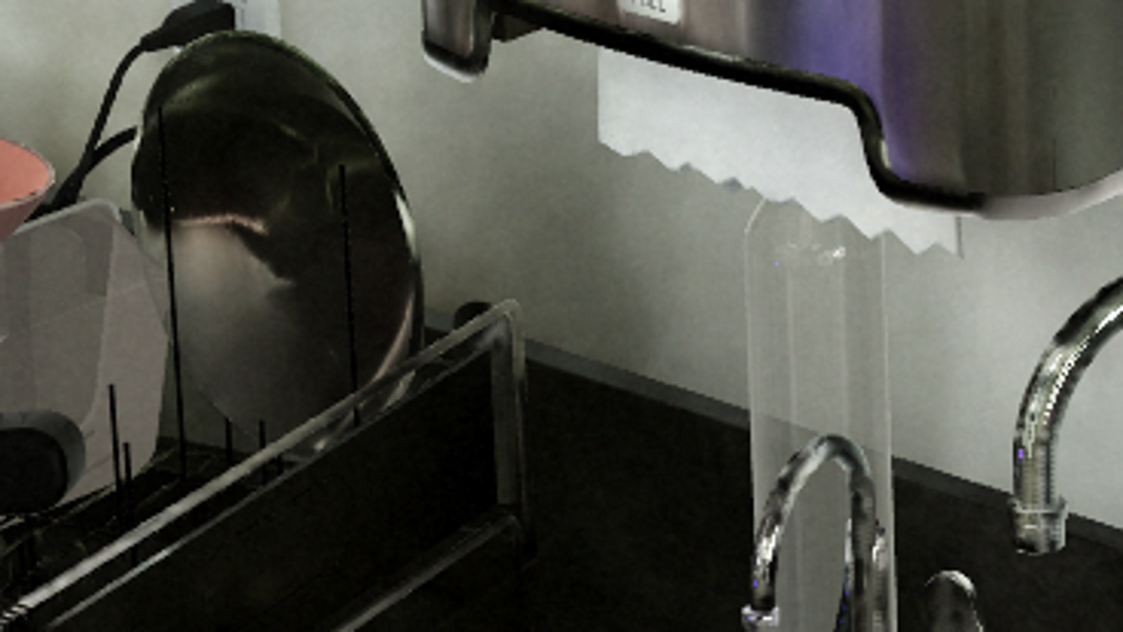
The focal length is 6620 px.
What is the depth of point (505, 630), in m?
2.92
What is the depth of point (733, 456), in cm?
291.5
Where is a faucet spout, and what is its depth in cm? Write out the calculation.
Location: (1054, 386)
Edges: (1020, 552), (1091, 296)
Apparent size = sqrt((1091 - 1020)^2 + (552 - 296)^2) = 266 px
Physical size ≈ 10.2 cm
Distance = focal length * physical size / apparent size = 6620 * 10.2 / 266 = 253.8 cm
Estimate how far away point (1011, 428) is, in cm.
280.8
